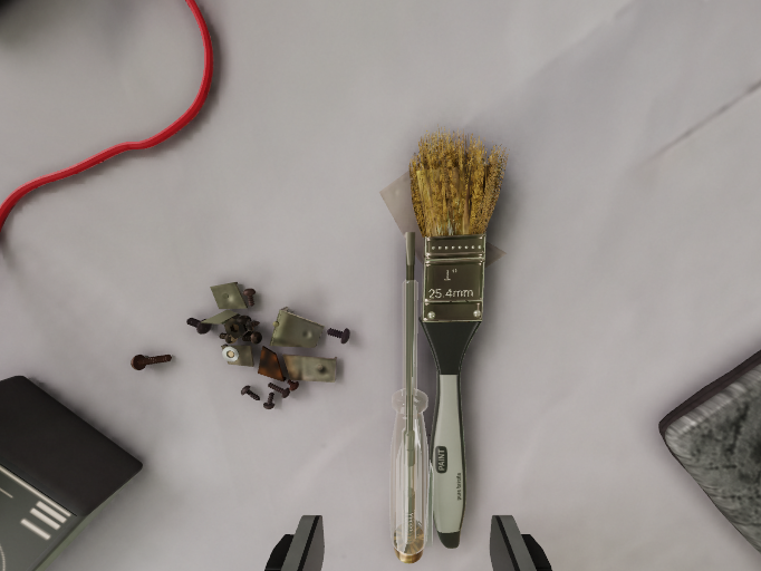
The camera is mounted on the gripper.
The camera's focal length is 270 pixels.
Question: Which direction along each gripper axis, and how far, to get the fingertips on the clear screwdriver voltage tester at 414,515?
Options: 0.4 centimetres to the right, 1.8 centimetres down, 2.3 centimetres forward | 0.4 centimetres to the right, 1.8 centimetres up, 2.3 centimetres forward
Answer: 0.4 centimetres to the right, 1.8 centimetres down, 2.3 centimetres forward

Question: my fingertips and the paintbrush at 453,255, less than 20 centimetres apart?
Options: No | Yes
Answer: Yes

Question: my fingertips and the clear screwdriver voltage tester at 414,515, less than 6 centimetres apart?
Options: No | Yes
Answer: Yes

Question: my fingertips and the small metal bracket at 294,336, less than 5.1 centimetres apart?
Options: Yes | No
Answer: No

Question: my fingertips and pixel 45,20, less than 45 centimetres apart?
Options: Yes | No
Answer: Yes

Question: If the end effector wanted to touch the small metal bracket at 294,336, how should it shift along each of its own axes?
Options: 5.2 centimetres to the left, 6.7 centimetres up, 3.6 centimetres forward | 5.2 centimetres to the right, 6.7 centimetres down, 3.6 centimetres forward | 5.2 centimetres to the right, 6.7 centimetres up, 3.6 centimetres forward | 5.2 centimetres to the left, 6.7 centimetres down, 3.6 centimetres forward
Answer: 5.2 centimetres to the left, 6.7 centimetres up, 3.6 centimetres forward

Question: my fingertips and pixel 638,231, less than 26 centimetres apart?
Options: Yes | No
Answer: Yes

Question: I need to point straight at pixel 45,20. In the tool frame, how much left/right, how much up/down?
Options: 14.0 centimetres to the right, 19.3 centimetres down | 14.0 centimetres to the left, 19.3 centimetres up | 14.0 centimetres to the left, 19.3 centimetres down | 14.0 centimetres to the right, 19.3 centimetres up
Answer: 14.0 centimetres to the left, 19.3 centimetres up

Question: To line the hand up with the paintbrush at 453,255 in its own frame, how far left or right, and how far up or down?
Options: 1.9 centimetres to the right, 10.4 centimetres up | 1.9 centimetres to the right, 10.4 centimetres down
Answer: 1.9 centimetres to the right, 10.4 centimetres up

